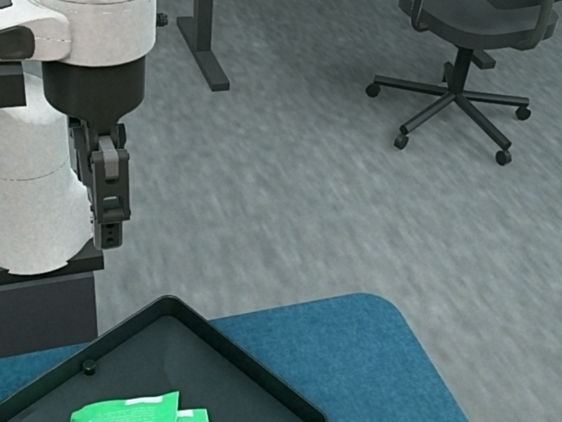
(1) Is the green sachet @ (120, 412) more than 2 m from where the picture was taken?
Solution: no
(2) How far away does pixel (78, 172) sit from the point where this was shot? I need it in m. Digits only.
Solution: 0.7
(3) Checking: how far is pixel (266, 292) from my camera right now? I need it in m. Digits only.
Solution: 2.1
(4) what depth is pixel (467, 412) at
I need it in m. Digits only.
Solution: 1.8
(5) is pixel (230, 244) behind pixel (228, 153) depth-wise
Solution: no
